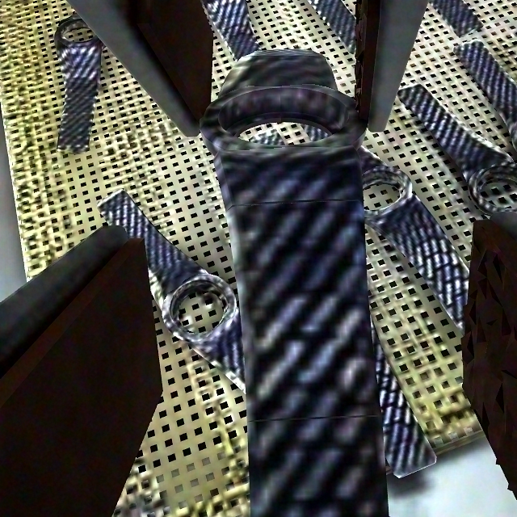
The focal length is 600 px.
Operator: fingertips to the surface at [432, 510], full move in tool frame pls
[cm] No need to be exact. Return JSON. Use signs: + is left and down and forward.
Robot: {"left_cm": -6, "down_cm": 15, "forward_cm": 13}
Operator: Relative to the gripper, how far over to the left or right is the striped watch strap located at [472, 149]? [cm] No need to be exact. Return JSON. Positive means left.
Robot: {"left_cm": -10}
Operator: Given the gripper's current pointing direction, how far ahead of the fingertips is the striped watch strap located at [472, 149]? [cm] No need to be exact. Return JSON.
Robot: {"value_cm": 27}
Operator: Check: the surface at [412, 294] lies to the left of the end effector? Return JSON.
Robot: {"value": false}
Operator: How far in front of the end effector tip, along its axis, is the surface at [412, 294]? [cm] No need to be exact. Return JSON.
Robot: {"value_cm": 21}
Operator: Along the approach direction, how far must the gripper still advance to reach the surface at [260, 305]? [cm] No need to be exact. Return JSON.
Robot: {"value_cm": 1}
